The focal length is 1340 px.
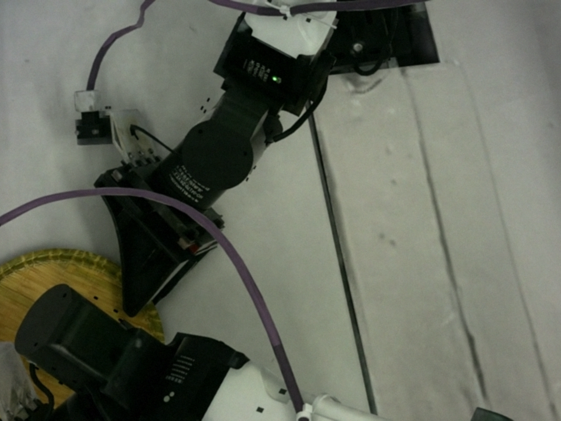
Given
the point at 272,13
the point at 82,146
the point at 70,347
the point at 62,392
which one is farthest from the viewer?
the point at 82,146

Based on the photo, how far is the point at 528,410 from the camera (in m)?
1.21

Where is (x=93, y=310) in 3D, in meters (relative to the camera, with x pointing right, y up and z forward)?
(-0.124, -0.067, 0.897)

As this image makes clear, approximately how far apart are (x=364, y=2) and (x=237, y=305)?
361 mm

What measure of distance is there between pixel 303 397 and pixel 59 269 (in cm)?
41.1

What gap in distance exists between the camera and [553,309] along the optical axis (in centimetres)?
124.2

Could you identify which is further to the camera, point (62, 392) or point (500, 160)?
point (500, 160)

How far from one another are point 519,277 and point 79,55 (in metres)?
0.46

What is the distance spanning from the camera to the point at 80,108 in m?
1.15

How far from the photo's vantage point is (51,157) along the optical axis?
1.23 m

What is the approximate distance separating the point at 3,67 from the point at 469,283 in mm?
475

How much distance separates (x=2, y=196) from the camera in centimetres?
121.2

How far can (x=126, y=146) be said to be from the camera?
1145mm

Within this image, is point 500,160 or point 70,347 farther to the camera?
point 500,160

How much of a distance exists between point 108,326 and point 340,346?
0.36 meters

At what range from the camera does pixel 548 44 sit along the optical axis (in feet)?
4.33

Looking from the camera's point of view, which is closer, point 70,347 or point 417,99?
point 70,347

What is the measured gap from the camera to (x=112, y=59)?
1264 millimetres

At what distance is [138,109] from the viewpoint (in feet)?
4.11

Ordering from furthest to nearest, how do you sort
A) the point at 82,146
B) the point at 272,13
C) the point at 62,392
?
1. the point at 82,146
2. the point at 62,392
3. the point at 272,13

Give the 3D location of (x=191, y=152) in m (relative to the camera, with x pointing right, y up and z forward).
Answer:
(-0.069, 0.045, 1.042)

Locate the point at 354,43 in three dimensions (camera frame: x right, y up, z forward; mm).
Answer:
(70, 158, 1273)

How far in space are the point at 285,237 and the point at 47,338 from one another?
0.38 m
